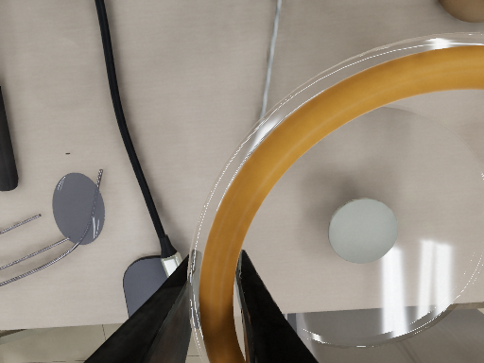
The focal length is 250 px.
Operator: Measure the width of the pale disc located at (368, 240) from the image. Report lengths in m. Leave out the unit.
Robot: 0.037
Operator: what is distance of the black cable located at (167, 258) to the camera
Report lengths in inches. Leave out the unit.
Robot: 6.1
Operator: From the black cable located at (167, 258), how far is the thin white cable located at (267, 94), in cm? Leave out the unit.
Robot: 11.4
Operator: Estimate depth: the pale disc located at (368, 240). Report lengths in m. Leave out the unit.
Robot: 0.137
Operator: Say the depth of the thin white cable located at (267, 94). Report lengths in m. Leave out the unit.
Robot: 0.143
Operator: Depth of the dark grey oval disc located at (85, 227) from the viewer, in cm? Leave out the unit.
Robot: 15.9
